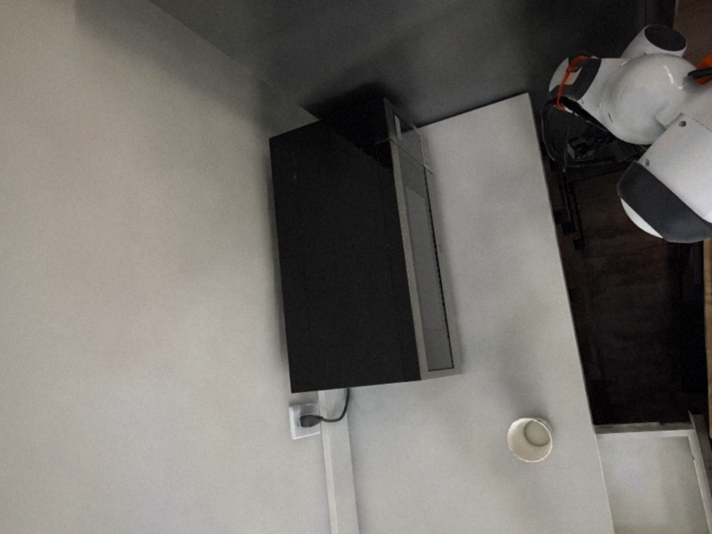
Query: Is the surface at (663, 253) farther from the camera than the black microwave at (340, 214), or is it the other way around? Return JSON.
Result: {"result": "surface at (663, 253)"}
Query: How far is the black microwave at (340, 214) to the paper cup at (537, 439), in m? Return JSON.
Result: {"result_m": 0.659}
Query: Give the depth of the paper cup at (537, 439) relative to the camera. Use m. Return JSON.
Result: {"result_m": 1.224}
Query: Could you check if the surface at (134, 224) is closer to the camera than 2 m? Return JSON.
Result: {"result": true}
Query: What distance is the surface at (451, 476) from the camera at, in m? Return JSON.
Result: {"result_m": 1.318}
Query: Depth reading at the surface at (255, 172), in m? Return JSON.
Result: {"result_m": 1.337}
